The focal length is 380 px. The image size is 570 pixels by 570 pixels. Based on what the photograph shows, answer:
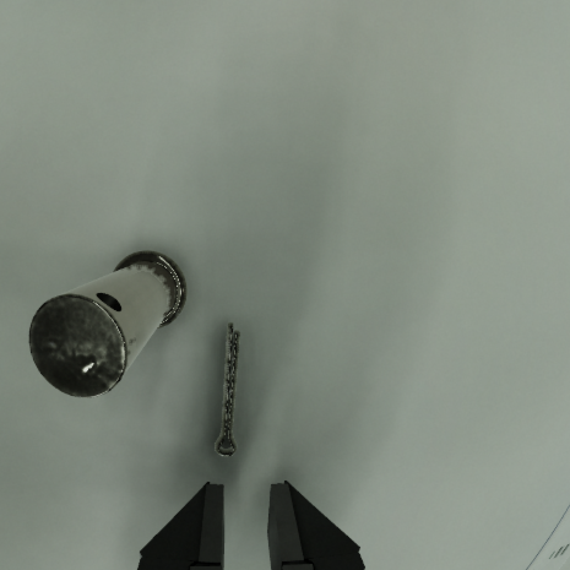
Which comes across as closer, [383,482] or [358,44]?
[358,44]

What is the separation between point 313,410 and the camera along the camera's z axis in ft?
0.448

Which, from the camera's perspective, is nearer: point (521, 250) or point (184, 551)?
point (184, 551)

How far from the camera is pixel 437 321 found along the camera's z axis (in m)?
0.139

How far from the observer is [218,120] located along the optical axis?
0.116 meters

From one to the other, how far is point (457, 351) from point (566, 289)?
71mm

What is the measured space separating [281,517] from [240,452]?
0.039m

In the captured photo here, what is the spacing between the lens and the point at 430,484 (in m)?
0.153

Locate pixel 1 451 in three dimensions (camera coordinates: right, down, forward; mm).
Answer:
(-122, 77, 122)

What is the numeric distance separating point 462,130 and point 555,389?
0.449 ft

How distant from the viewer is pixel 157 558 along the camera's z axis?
79 millimetres

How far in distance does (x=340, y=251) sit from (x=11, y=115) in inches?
5.19

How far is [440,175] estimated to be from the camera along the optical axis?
0.130 metres

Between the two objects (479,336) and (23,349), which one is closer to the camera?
(23,349)

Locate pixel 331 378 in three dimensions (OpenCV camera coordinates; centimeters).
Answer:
(1.8, 3.4, 13.5)

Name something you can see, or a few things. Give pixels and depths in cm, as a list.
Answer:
- silver metal pin (99,345): 5.8 cm
- silver cotter pin (231,450): 13.1 cm

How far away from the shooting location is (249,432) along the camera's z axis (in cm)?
13.4

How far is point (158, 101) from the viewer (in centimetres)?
11.1
